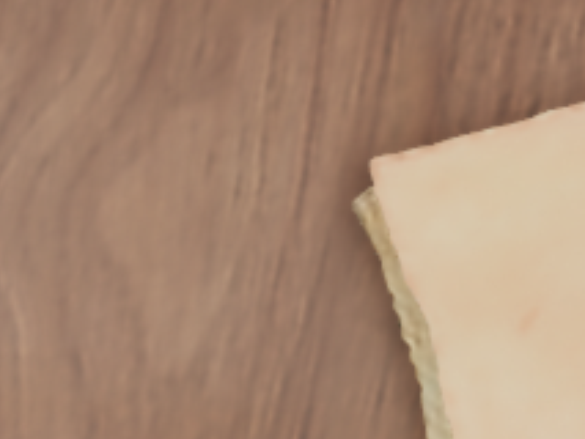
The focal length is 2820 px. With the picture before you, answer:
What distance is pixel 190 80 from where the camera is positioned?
48.4 cm

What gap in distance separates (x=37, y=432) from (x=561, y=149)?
0.098 meters

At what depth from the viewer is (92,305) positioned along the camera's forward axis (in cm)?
46.9

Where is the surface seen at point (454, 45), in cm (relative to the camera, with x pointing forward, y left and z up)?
(48.1, -2.8, 3.0)

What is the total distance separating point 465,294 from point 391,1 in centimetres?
6.0

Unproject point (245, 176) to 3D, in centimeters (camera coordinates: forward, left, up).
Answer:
(47.5, 0.8, 0.7)

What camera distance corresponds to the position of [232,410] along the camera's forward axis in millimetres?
458

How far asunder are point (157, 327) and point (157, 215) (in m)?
0.021

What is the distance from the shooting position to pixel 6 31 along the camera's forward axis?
0.493 meters

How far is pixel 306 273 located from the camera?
0.467 m

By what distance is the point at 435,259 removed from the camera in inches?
18.02

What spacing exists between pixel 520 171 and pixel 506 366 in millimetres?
35

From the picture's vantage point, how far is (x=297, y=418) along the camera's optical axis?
45.6 centimetres

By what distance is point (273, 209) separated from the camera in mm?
472

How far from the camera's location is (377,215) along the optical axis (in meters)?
0.465

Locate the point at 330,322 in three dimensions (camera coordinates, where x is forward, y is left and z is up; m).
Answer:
(0.462, -0.006, -0.017)
